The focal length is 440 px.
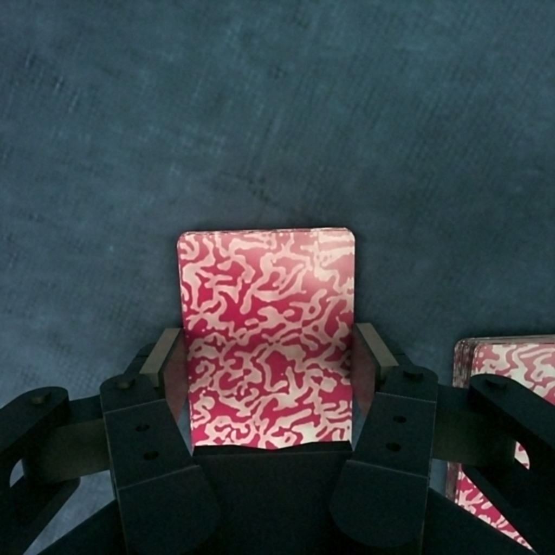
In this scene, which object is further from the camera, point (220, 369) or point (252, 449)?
point (220, 369)

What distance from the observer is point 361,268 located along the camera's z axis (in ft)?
0.51

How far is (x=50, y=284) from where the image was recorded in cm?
15.3

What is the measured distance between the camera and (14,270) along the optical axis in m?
0.15

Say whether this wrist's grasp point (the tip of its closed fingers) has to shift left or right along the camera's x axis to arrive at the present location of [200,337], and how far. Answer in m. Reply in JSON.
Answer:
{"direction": "left", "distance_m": 0.023}

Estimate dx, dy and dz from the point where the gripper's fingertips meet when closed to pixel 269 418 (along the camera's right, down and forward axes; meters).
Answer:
(0.000, 0.024, 0.005)

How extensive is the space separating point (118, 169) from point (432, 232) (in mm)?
107

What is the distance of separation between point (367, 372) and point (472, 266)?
0.06m

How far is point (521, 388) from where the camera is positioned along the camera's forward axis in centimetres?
10.4

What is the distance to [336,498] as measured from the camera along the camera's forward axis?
60 mm

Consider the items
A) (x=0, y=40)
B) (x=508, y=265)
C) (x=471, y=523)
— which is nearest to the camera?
(x=471, y=523)

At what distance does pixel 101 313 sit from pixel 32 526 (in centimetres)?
7.5

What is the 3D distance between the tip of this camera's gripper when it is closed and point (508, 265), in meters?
0.09

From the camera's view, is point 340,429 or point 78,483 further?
point 340,429

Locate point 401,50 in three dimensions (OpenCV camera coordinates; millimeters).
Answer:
(39, -71, 139)

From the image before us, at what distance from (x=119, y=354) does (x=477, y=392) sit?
11.8 centimetres

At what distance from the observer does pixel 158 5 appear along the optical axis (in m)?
0.13

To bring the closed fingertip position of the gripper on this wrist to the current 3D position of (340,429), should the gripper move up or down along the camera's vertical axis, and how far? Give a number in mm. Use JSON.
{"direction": "down", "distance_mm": 28}

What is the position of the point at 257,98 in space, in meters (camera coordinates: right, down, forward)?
(-0.006, -0.057, 0.141)

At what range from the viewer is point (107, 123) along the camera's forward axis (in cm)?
14.1

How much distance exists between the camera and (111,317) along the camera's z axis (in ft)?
0.51

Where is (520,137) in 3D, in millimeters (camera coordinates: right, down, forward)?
(80, -46, 147)

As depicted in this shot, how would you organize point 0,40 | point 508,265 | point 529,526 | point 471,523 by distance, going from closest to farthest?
point 471,523
point 529,526
point 0,40
point 508,265

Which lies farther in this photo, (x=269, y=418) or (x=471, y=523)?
(x=269, y=418)

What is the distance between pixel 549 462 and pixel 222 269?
100mm

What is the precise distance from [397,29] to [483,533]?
135mm

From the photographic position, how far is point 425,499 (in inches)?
2.37
